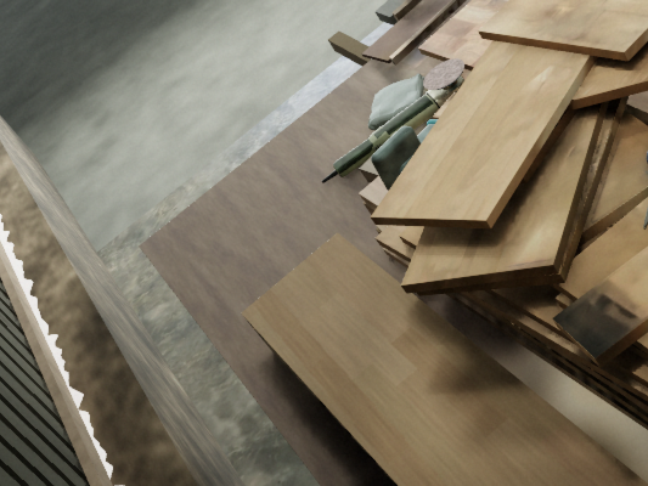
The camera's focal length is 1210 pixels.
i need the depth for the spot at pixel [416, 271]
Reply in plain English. Looking through the camera, the spot at pixel [416, 271] is about 1.70 meters away.
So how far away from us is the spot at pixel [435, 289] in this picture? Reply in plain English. The image puts the spot at pixel [435, 289] at a depth of 1.69 meters.
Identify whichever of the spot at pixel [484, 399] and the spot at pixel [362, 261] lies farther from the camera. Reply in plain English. Of the spot at pixel [484, 399] and the spot at pixel [362, 261], the more remote from the camera is the spot at pixel [362, 261].
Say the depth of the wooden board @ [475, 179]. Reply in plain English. In camera coordinates, the wooden board @ [475, 179] has a depth of 1.69 meters.
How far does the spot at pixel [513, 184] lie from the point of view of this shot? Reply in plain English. From the lens, the spot at pixel [513, 184] is about 1.65 meters away.
